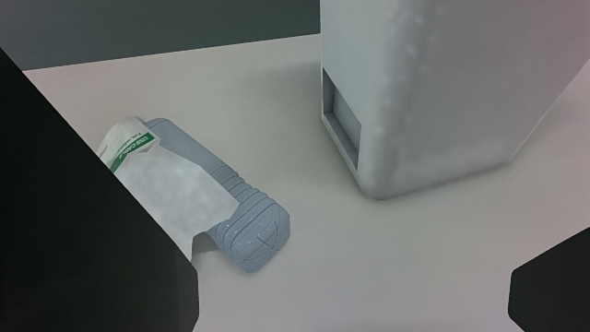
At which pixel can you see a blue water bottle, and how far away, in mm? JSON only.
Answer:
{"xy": [253, 217], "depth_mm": 315}

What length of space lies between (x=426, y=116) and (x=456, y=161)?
4.28 inches

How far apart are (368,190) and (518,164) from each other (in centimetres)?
19.6

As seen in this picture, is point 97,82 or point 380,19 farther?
point 97,82

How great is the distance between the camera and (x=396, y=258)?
34.8 centimetres

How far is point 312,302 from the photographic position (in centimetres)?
32.1

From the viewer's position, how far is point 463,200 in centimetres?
39.2

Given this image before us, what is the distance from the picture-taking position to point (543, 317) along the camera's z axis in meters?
0.073

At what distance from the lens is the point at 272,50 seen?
1.930 feet

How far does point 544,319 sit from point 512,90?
290mm

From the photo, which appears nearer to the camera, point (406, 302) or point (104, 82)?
point (406, 302)

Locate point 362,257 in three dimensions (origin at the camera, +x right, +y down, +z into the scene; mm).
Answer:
(67, 91, 349)

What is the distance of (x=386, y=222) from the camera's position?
1.227 feet

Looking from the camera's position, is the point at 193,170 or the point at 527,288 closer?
the point at 527,288

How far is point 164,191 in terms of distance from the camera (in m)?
0.337

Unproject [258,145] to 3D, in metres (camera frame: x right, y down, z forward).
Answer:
(-0.046, -0.026, 0.448)

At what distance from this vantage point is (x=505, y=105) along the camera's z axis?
32.3 centimetres

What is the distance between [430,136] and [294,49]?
1.118 feet
